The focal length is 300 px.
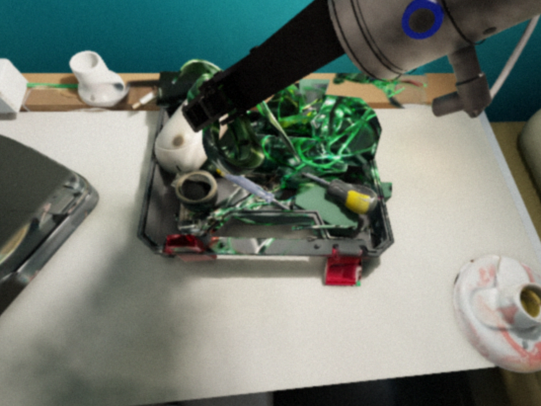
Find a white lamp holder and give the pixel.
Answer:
[486,298]

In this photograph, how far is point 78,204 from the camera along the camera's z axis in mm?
368

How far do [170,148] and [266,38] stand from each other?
0.247 meters

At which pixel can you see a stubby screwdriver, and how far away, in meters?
(361, 199), 0.344 meters

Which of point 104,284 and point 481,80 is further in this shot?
point 104,284

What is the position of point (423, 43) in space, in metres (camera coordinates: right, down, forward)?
(0.057, -0.059, 0.113)

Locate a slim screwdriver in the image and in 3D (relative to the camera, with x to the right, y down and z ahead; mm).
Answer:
[256,192], at (-18, -13, 391)

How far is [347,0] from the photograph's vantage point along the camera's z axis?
4.58 inches

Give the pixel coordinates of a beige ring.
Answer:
[211, 196]

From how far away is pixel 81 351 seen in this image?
0.332 m

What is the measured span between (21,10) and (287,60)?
1.541 feet

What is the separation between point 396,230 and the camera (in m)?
0.398

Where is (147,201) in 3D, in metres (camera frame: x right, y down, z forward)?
(-0.145, -0.002, 0.365)

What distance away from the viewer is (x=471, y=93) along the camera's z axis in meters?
0.126

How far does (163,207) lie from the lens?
15.67 inches

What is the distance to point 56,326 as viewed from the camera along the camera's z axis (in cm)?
34.2

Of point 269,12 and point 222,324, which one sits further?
point 269,12

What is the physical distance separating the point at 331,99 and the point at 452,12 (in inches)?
11.54

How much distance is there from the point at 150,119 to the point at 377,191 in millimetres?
344

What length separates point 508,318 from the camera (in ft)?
1.089

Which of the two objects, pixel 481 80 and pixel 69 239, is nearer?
pixel 481 80
